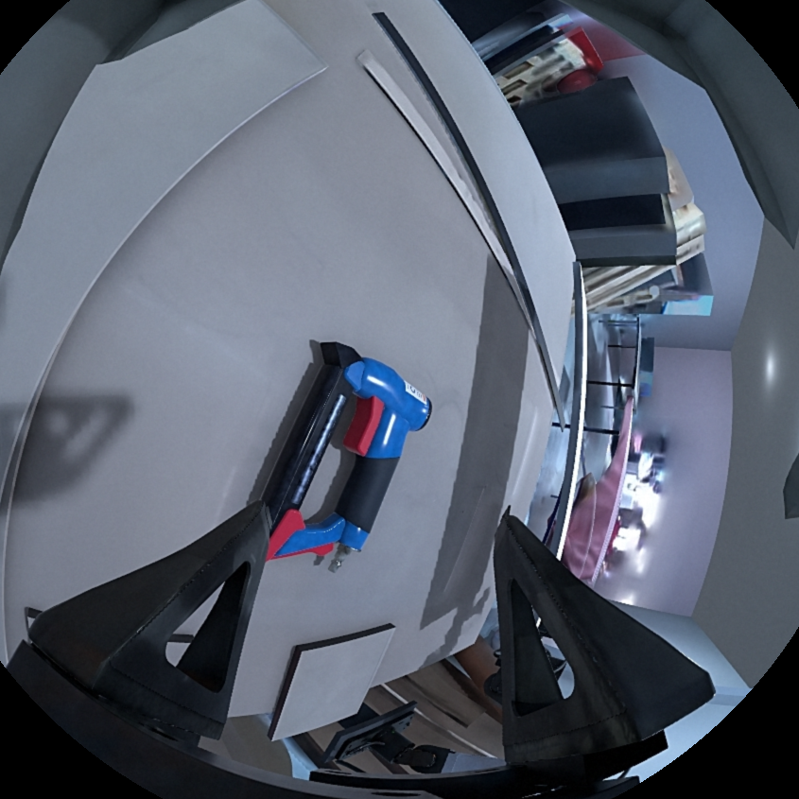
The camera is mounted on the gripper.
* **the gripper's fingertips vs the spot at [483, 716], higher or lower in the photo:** Higher.
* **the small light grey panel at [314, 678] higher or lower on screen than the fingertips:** Lower.
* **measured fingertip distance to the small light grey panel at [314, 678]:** 393mm.
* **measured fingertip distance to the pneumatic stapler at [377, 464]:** 218mm.
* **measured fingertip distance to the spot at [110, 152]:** 261mm.
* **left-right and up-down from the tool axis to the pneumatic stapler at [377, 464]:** Left by 20mm, down by 126mm.
